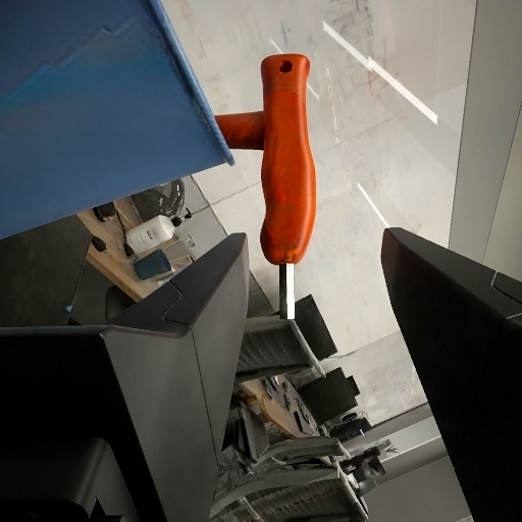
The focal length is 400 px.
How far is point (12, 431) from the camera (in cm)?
4.5
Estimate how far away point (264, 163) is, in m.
0.135
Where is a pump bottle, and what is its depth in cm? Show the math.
Location: (160, 223)
Edge pixels: (154, 217), (165, 240)
Size in pixels = sqrt((165 - 154)^2 + (240 - 217)^2) = 25 px
Physical size ≈ 7.1 cm
Distance from the camera = focal length * physical size / size in pixels = 400 * 7.1 / 25 = 113.6 cm
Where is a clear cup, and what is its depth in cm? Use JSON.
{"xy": [177, 248], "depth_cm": 139.6}
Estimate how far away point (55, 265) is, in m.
0.258
